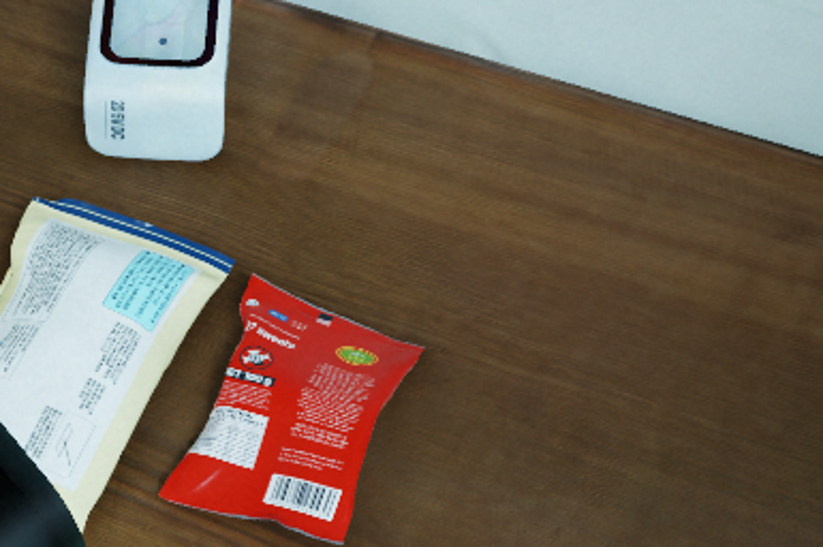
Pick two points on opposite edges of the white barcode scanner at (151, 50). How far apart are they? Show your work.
True size: about 8.9 cm
Endpoints: (87, 46), (228, 56)
Size in pixels = sqrt((228 - 87)^2 + (56 - 46)^2) = 141 px
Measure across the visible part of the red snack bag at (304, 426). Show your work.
True size: about 9.0 cm
Endpoints: (220, 391), (365, 452)
Size in pixels = sqrt((365 - 220)^2 + (452 - 391)^2) = 157 px
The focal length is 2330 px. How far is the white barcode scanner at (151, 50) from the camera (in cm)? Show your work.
Depth = focal length * true size / size in pixels = 2330 * 8.9 / 141 = 147.1 cm
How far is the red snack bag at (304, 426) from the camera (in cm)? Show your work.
Depth = focal length * true size / size in pixels = 2330 * 9.0 / 157 = 133.6 cm
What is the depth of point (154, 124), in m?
1.472
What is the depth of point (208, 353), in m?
1.376
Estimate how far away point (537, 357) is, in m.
1.361
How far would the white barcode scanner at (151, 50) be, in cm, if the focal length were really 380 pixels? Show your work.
Depth = focal length * true size / size in pixels = 380 * 8.9 / 141 = 24.0 cm
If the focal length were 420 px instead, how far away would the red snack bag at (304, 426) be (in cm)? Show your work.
Depth = focal length * true size / size in pixels = 420 * 9.0 / 157 = 24.1 cm
